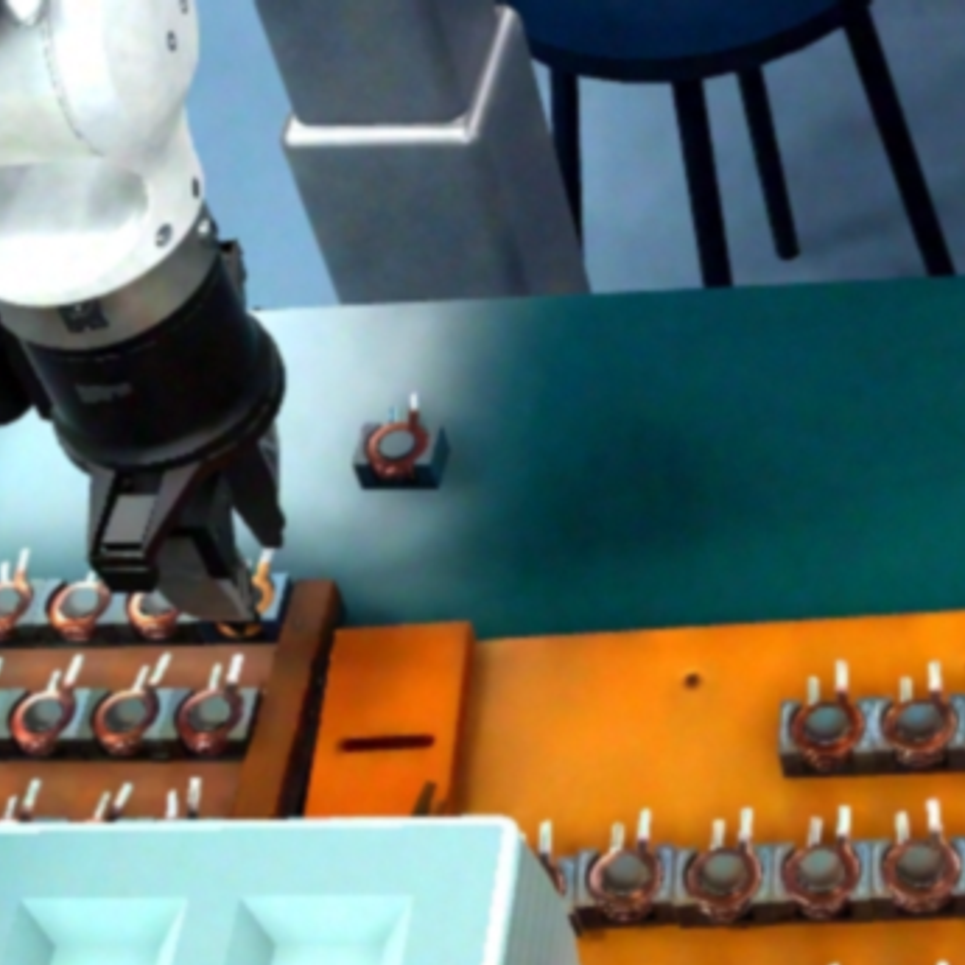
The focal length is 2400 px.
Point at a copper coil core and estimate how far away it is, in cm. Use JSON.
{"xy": [818, 888], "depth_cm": 78.1}
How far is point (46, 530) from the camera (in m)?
0.981
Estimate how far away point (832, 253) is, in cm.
210.3
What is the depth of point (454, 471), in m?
0.965
